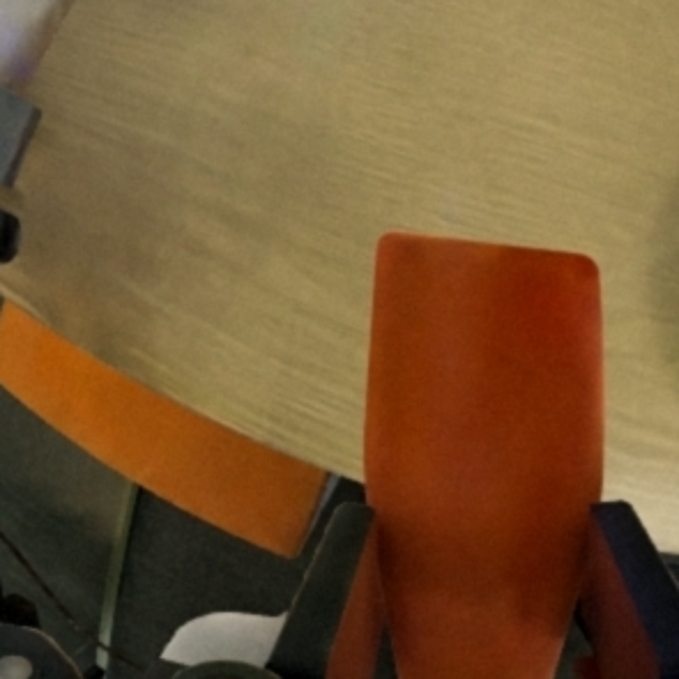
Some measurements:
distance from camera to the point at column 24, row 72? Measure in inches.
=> about 11.9 in
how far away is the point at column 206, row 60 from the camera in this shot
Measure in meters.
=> about 0.255 m
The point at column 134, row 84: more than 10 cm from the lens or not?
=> yes
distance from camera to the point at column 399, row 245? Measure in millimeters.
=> about 88 mm
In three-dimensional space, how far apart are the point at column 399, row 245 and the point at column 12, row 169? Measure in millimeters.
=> about 287 mm
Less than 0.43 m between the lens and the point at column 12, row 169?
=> yes
